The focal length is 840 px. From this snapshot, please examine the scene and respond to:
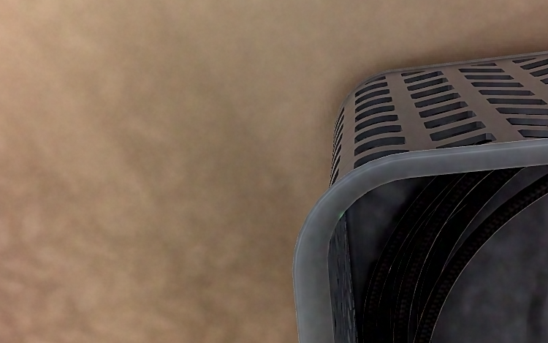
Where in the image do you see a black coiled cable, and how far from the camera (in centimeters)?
(449, 198), 26.3 centimeters

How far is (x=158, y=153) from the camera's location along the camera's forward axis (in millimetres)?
289

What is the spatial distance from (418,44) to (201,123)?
0.252 ft

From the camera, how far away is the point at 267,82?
0.281m

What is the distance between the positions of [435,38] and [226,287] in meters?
0.114

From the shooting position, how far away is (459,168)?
0.498 feet

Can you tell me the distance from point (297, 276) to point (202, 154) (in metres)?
0.137

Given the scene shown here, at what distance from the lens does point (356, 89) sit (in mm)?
269

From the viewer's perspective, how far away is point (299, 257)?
15.6cm

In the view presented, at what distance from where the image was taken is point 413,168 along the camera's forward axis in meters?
0.151

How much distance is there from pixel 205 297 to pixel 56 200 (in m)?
0.063

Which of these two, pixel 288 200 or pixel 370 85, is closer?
pixel 370 85

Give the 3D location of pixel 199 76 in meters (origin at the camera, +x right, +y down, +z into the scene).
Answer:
(-0.025, -0.032, 0.281)

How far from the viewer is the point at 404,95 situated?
231mm

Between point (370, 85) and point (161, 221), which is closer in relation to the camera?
point (370, 85)

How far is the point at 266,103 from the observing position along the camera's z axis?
28.3 centimetres

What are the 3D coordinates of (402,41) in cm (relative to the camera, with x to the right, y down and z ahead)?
(4.2, -4.3, 27.6)

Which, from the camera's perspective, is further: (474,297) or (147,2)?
(474,297)
